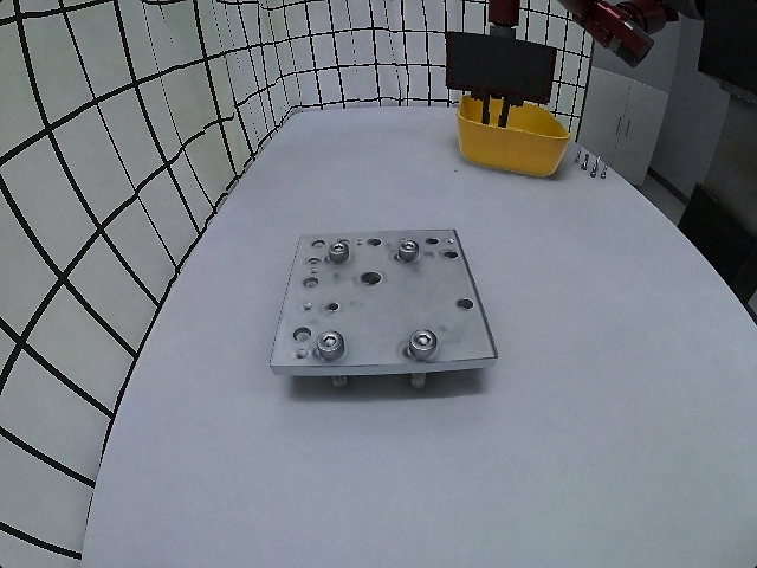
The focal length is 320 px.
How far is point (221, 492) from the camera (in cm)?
13.3
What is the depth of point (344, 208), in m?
0.331
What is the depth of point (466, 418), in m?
0.166
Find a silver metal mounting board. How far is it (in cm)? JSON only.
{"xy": [363, 279], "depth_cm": 19.9}
